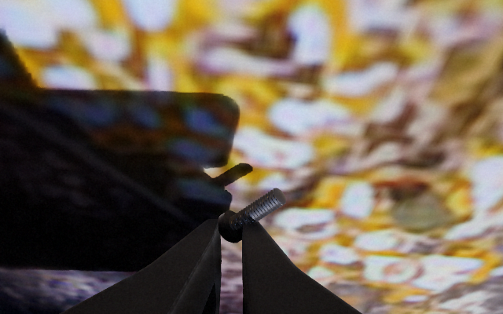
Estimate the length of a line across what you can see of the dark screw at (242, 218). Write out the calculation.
Actual span ≈ 1.6 cm
Endpoints: (220, 234), (282, 193)
Span in the image = √((282 - 220)² + (234 - 193)²) = 74 px
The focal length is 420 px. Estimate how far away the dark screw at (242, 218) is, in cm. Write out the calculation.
Depth = focal length · actual span / span in the image = 420 · 1.6 / 74 = 9.1 cm
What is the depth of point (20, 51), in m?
0.07
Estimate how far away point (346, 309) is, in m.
0.04
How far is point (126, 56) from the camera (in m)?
0.07
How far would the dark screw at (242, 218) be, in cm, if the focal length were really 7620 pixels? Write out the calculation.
Depth = focal length · actual span / span in the image = 7620 · 1.6 / 74 = 164.8 cm
